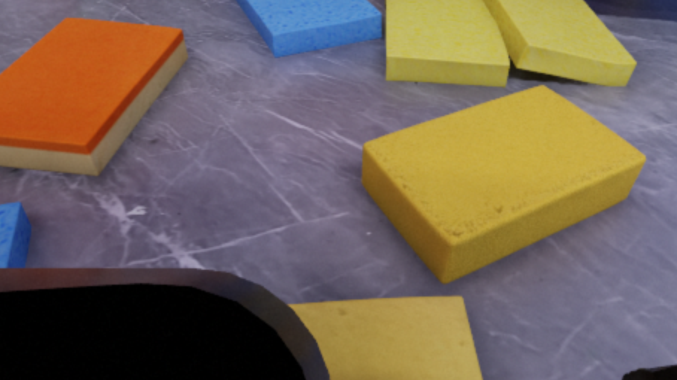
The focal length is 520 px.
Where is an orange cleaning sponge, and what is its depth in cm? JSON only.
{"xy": [73, 125], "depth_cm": 23.5}
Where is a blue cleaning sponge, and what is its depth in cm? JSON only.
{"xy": [288, 26], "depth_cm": 32.5}
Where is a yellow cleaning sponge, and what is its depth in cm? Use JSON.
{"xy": [528, 148], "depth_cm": 23.1}
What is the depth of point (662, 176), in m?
0.265
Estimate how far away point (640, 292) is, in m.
0.211
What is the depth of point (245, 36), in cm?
34.6
